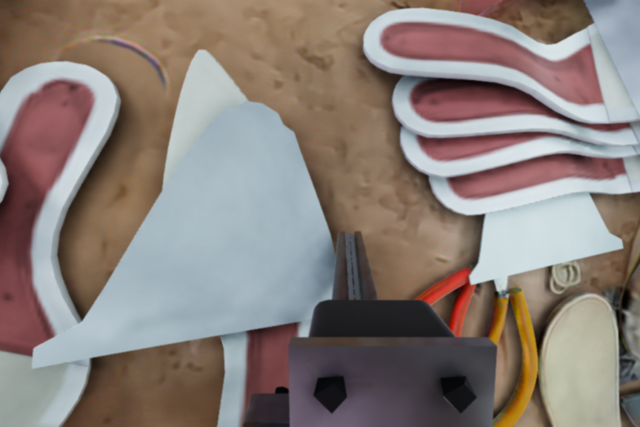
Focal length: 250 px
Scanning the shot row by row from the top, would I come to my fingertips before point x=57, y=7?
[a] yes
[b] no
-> b
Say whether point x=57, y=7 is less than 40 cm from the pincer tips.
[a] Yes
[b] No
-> a
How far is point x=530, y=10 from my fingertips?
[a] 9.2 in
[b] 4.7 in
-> a
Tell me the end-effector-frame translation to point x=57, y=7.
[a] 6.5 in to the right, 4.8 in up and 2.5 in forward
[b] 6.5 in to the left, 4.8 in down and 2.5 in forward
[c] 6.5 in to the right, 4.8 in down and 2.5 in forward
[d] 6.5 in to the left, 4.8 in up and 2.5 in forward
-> d
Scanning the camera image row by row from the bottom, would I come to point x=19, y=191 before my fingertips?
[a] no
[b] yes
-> a
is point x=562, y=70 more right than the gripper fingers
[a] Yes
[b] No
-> a
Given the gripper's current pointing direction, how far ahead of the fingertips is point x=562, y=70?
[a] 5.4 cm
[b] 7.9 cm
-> b
